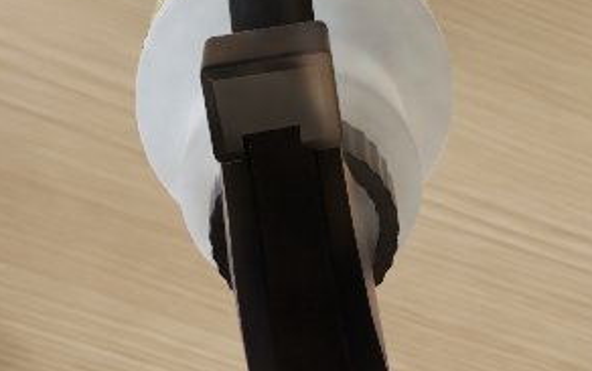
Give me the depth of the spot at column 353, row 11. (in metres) 0.284 m
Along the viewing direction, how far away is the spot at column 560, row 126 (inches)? 17.4 in
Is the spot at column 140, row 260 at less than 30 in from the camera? yes
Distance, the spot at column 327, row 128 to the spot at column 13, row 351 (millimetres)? 310 mm
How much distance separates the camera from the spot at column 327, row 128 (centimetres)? 17.8 cm
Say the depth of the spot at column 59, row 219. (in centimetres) 45.0 cm
